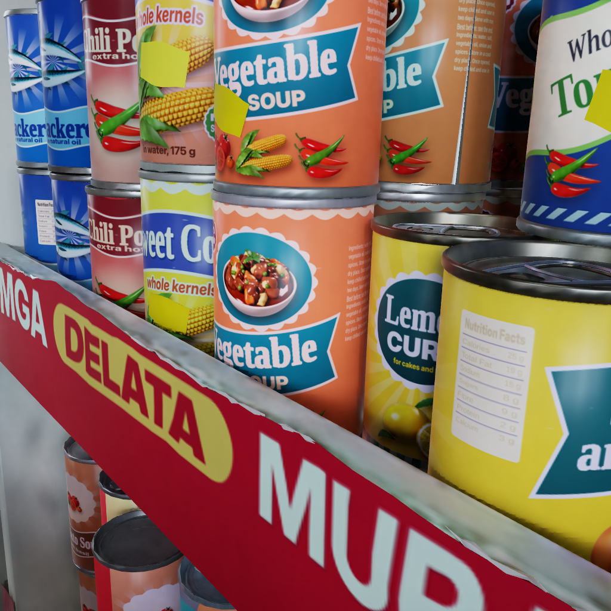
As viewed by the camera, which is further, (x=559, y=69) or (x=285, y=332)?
(x=285, y=332)

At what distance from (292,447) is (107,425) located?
0.411 feet

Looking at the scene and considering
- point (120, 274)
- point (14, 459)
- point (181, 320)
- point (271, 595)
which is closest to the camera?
point (271, 595)

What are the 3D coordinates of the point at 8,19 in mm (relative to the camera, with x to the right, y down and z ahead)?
(-155, -149, 348)

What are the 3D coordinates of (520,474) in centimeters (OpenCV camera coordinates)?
(4.2, 3.3, 13.0)

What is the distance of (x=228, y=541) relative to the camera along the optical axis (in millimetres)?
191

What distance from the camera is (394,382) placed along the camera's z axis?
190 millimetres

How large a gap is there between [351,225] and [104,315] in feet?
0.36

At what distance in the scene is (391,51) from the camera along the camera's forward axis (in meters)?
0.21

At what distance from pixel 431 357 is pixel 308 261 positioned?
0.148 feet

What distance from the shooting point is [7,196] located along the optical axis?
1.320 ft

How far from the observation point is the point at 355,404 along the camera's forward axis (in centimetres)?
21.9

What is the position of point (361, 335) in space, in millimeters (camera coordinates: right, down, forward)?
(18, 10, 214)

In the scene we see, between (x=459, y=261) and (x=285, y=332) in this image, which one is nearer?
(x=459, y=261)

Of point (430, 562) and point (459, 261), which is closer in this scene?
point (430, 562)

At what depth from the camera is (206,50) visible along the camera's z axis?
0.729 feet

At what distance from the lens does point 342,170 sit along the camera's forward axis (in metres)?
0.19

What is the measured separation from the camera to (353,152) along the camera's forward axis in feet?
0.63

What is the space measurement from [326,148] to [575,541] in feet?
0.38

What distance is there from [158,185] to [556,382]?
162 millimetres

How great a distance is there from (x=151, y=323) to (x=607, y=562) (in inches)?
6.73

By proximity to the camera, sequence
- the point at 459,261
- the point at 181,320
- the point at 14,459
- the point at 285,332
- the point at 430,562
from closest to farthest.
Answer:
the point at 430,562, the point at 459,261, the point at 285,332, the point at 181,320, the point at 14,459

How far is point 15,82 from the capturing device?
355 millimetres
